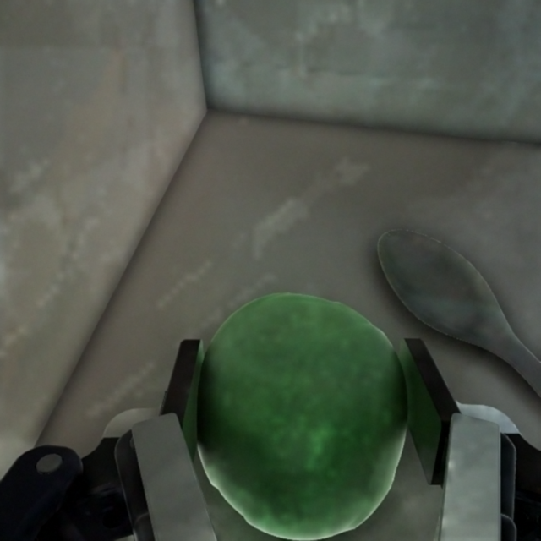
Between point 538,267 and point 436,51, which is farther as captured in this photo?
point 436,51

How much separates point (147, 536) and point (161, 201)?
188mm

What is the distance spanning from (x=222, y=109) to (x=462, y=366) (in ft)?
0.68

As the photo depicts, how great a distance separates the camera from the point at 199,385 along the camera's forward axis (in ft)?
0.45

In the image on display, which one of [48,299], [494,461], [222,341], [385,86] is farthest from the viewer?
[385,86]

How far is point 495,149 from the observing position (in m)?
0.28

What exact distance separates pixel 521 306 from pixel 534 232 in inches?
1.90

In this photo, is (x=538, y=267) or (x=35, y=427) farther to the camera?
(x=538, y=267)

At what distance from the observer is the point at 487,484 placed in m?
0.09

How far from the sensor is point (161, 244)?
0.756 ft

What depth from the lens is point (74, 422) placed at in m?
0.17

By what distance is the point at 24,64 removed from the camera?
0.450ft

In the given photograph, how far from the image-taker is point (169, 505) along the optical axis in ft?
0.28

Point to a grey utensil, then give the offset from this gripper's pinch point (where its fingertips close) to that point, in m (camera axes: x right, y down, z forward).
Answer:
(459, 290), offset (0.071, -0.018, 0.051)

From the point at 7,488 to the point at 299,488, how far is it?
0.211 feet

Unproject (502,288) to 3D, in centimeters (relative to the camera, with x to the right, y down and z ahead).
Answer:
(10.1, 0.8, 21.2)

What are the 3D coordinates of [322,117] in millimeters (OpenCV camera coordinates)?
(31, -92, 293)

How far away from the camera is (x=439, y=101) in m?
0.27

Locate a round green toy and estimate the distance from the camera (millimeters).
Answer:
(292,442), 120 millimeters
